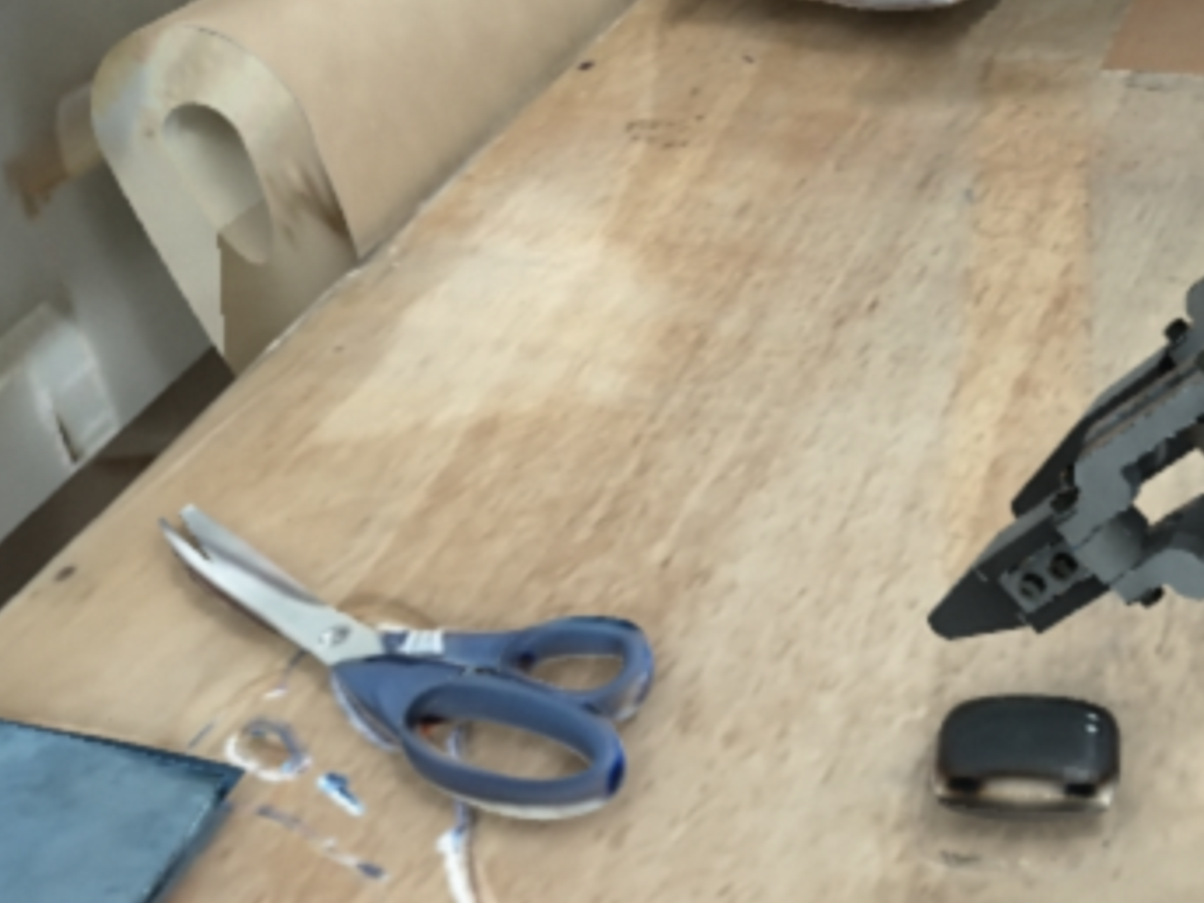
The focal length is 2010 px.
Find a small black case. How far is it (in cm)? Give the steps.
Pixel: (992, 771)
Opposite edges: (931, 757), (1122, 757)
Size in the image = 1122 − 931 = 191 px
True size ≈ 5.2 cm
Depth = focal length × true size / size in the image = 2010 × 5.2 / 191 = 54.7 cm
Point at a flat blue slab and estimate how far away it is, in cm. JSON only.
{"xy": [1, 824], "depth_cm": 59.7}
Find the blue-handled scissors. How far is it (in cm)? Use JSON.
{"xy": [411, 694], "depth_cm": 61.7}
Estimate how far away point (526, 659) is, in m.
0.627
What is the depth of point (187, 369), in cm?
101.4
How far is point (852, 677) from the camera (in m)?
0.614
